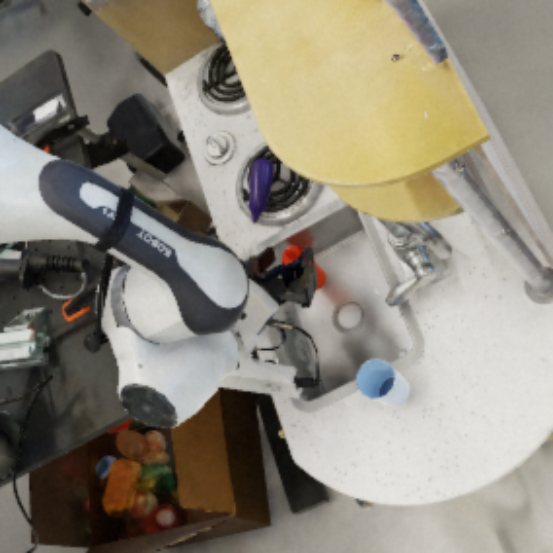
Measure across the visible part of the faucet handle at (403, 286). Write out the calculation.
True span ≈ 7.4 cm
Edge pixels: (387, 303), (430, 261)
Span in the image = √((430 - 387)² + (303 - 261)²) = 60 px
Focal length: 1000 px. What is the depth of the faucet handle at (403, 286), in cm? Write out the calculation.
Distance = focal length × true span / span in the image = 1000 × 7.4 / 60 = 123.3 cm
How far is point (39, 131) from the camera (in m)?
1.440
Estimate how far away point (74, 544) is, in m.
1.789
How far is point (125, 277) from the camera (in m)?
1.058
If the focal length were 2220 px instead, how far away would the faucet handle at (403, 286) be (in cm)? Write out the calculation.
Distance = focal length × true span / span in the image = 2220 × 7.4 / 60 = 273.8 cm
